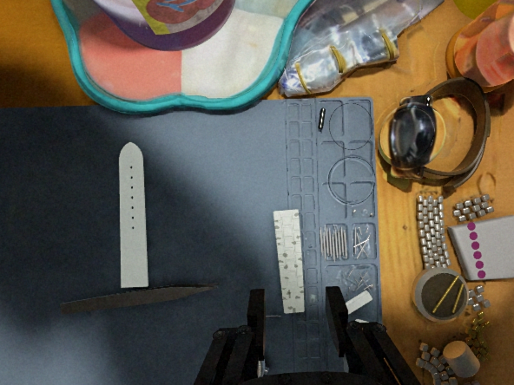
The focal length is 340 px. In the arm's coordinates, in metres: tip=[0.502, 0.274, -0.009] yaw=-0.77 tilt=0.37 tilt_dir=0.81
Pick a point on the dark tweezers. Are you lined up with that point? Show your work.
Dark tweezers: at (159, 295)
Spot straight below the gripper: (290, 276)
Error right in the picture: about -0.089 m
Error up in the picture: about -0.013 m
Picture right, in the arm's axes = (cos(yaw), sin(yaw)) = (cos(-0.77), sin(-0.77)) = (0.718, -0.696)
Picture up, in the arm's axes = (-sin(yaw), cos(yaw)) = (0.696, 0.718)
Move = error right * picture right + error up * picture up = -0.089 * (0.718, -0.696) + (-0.013) * (0.696, 0.718) = (-0.073, 0.053) m
Target = tip + move = (0.502, 0.274) + (-0.073, 0.053) = (0.429, 0.327) m
Length of the move = sqrt((-0.073)^2 + 0.053^2) = 0.090 m
Lined up (within 0.02 m)? 0.090 >= 0.02, so no
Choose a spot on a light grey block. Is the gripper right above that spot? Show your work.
Light grey block: at (491, 258)
Spot straight below the gripper: (290, 276)
Error right in the picture: about 0.139 m
Error up in the picture: about 0.009 m
Picture right, in the arm's axes = (cos(yaw), sin(yaw)) = (cos(-0.77), sin(-0.77)) = (0.718, -0.696)
Picture up, in the arm's axes = (-sin(yaw), cos(yaw)) = (0.696, 0.718)
Move = error right * picture right + error up * picture up = 0.139 * (0.718, -0.696) + 0.009 * (0.696, 0.718) = (0.106, -0.090) m
Target = tip + move = (0.502, 0.274) + (0.106, -0.090) = (0.608, 0.184) m
Length of the move = sqrt(0.106^2 + (-0.090)^2) = 0.139 m
Lined up (within 0.02 m)? 0.139 >= 0.02, so no
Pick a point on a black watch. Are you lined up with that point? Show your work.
Black watch: at (424, 133)
Spot straight below the gripper: (290, 276)
Error right in the picture: about 0.084 m
Error up in the picture: about 0.093 m
Picture right, in the arm's axes = (cos(yaw), sin(yaw)) = (cos(-0.77), sin(-0.77)) = (0.718, -0.696)
Picture up, in the arm's axes = (-sin(yaw), cos(yaw)) = (0.696, 0.718)
Move = error right * picture right + error up * picture up = 0.084 * (0.718, -0.696) + 0.093 * (0.696, 0.718) = (0.125, 0.008) m
Target = tip + move = (0.502, 0.274) + (0.125, 0.008) = (0.627, 0.282) m
Length of the move = sqrt(0.125^2 + 0.008^2) = 0.125 m
Lined up (within 0.02 m)? 0.125 >= 0.02, so no
